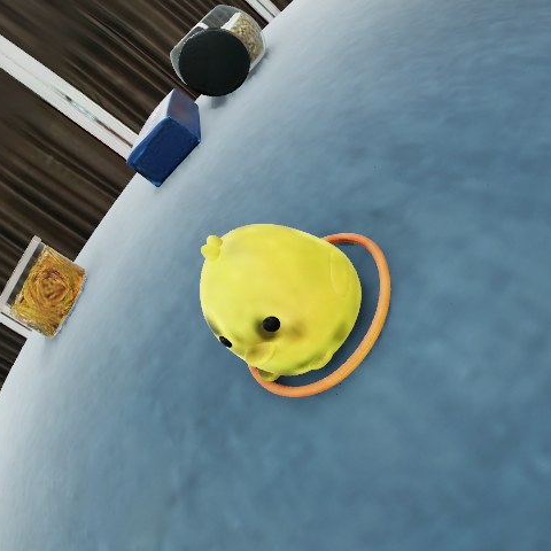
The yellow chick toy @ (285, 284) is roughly 3.5 cm across.
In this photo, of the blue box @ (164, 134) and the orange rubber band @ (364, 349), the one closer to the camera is the orange rubber band.
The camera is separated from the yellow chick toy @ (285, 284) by 7.1 cm.
